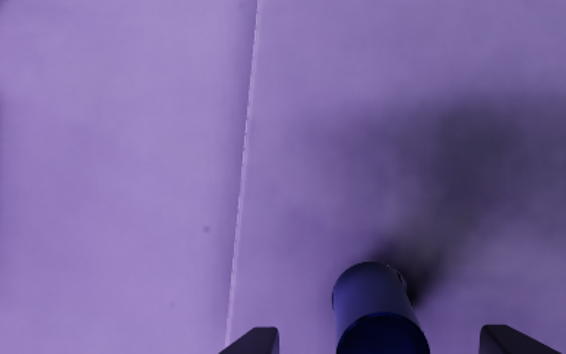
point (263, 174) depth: 14.1 cm
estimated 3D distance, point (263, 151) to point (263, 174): 0.5 cm
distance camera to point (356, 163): 13.9 cm
